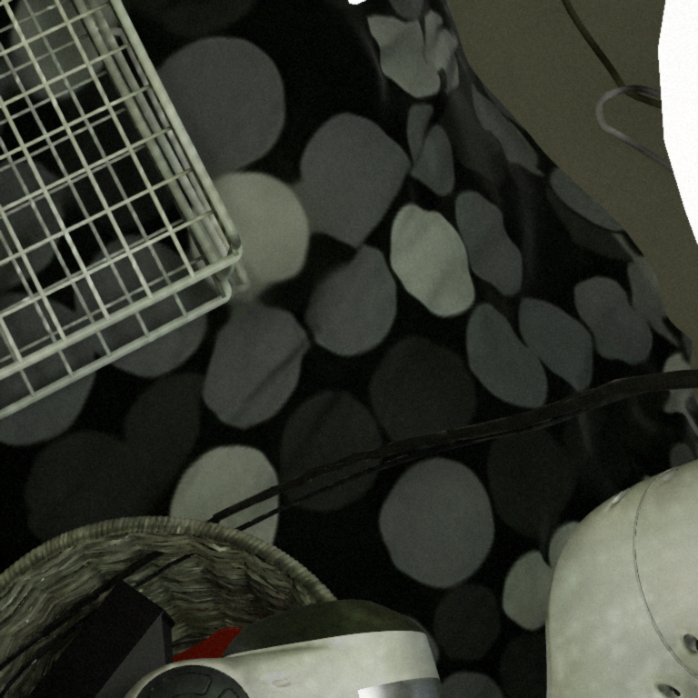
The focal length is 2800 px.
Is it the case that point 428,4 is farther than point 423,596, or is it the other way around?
point 428,4

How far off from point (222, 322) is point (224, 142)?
0.127 metres

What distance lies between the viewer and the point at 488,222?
2.042 meters

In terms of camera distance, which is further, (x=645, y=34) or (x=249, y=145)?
(x=645, y=34)

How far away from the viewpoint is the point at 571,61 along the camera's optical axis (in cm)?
276.2

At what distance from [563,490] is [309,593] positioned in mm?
378

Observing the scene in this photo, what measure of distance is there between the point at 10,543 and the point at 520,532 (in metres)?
0.345

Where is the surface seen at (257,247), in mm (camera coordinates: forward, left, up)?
(1946, 63, 70)

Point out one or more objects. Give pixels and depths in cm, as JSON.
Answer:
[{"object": "white wire shelf rack", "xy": [108, 358], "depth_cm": 175.0}]

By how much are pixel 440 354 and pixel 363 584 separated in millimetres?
175

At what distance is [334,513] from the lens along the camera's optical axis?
1.891 metres

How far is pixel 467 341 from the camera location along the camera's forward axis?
1951 millimetres

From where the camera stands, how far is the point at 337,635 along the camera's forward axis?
1460 millimetres

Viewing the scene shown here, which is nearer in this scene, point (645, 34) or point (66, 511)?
point (66, 511)

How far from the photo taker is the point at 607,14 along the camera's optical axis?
277.2 cm

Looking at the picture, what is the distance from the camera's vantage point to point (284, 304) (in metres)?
1.903

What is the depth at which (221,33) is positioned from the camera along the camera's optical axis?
1953 mm

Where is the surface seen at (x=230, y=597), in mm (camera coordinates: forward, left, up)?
(1771, 75, -157)
